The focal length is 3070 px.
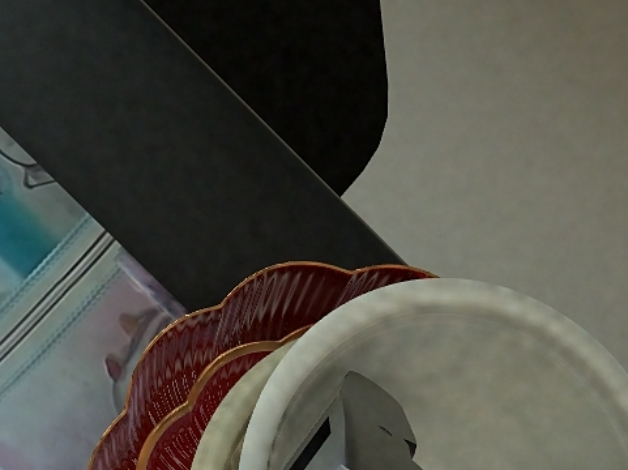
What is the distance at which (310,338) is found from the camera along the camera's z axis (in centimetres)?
92.9

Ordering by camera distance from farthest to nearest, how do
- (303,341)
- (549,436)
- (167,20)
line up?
1. (167,20)
2. (549,436)
3. (303,341)

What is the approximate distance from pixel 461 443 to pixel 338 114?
62.7 centimetres

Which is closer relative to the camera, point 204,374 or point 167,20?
point 204,374

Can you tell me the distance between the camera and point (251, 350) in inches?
40.49

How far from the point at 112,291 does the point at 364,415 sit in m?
0.18

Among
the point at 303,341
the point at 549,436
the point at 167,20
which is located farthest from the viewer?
the point at 167,20

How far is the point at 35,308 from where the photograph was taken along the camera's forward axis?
40.73 inches

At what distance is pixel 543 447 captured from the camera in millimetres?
991

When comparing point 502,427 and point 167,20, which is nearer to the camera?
point 502,427

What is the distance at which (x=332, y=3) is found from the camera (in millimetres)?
1627

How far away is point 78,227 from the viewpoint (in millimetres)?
1049

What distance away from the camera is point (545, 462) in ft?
3.26

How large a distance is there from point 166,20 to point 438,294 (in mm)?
656

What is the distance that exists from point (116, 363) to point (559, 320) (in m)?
0.17

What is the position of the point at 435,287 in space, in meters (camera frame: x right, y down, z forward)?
(0.038, 0.016, 0.950)

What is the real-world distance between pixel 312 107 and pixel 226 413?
649 mm

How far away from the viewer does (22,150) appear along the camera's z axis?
3.437 ft

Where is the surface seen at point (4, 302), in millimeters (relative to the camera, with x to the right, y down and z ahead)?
(-104, 23, 1030)

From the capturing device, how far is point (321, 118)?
160.6 centimetres

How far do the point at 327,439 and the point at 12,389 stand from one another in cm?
17.4

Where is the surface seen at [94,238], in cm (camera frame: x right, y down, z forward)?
(-7.5, 0.1, 105.0)

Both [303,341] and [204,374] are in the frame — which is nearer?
[303,341]
